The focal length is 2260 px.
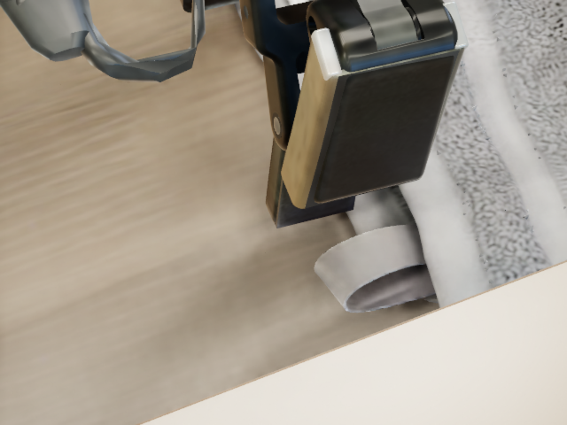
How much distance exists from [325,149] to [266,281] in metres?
0.080

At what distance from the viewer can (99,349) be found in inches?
21.70

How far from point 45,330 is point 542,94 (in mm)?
143

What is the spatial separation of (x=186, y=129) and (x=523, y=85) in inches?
3.50

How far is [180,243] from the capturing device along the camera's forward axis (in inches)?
22.50

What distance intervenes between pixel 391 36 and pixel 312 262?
11.1 centimetres

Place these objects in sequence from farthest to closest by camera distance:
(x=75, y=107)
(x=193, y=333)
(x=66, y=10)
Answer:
(x=75, y=107) > (x=193, y=333) > (x=66, y=10)

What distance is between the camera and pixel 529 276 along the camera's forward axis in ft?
1.361

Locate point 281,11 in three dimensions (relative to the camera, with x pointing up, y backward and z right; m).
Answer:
(0.047, -0.522, -0.001)

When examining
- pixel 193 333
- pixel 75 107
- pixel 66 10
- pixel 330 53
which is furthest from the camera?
pixel 75 107

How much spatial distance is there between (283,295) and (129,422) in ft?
0.175

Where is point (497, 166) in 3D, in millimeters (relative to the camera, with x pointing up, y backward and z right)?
(11, -567, 54)

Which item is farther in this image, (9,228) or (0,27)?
(0,27)

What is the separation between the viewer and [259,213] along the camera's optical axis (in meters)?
0.579

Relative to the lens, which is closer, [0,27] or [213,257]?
[213,257]

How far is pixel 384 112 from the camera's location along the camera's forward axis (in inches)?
19.18

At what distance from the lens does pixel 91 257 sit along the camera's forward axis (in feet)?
1.860

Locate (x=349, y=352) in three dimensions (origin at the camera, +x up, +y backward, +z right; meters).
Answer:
(-0.025, -0.402, 0.012)

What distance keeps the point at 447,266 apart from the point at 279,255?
4.9 centimetres

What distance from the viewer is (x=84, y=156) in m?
0.586

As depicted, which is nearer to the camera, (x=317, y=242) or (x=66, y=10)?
(x=66, y=10)

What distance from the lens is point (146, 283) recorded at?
563 millimetres

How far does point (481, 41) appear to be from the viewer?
0.596 m
